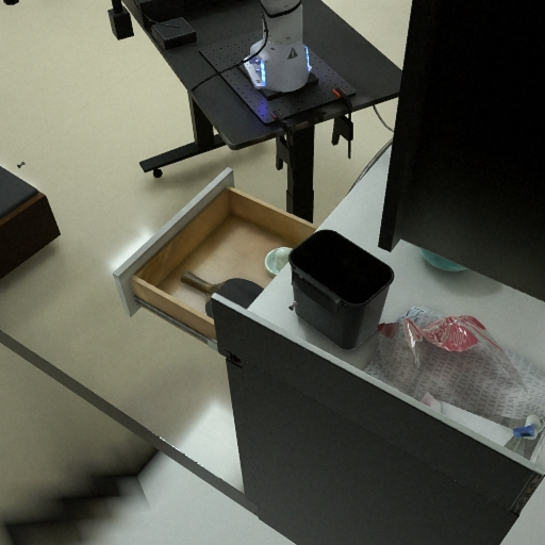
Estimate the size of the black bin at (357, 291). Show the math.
Physical span ≈ 22.1 cm
Edges: (288, 256), (380, 317)
Span in the image = √((380 − 288)² + (317 − 256)²) = 110 px
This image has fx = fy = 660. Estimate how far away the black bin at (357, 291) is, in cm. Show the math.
Distance from the camera = focal length × physical span / span in the image = 660 × 22.1 / 110 = 132.6 cm
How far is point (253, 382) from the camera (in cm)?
136.2
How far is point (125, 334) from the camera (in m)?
2.43
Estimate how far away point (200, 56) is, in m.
2.08
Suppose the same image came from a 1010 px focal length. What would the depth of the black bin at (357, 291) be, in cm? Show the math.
Distance from the camera = focal length × physical span / span in the image = 1010 × 22.1 / 110 = 202.9 cm
